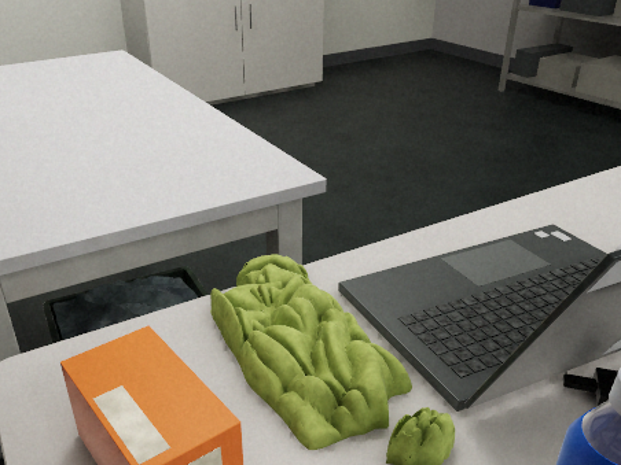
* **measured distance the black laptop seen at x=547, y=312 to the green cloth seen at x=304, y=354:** 29cm.
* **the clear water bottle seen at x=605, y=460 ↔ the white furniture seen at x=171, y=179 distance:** 87cm.
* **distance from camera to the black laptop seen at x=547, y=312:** 71cm.
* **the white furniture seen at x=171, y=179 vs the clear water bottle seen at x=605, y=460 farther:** The white furniture.
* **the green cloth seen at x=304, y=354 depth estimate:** 61cm.
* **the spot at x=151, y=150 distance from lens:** 120cm.
